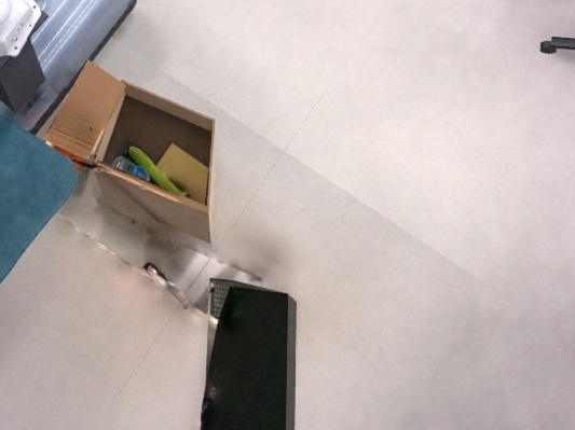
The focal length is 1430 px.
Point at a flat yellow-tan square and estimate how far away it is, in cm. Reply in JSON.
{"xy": [194, 182], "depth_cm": 441.8}
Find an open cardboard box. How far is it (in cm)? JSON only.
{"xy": [80, 108], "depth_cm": 435.7}
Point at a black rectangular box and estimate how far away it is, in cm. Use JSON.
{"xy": [265, 361], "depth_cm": 452.9}
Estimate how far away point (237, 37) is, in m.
4.86
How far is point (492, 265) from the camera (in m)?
4.70
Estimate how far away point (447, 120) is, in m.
4.82
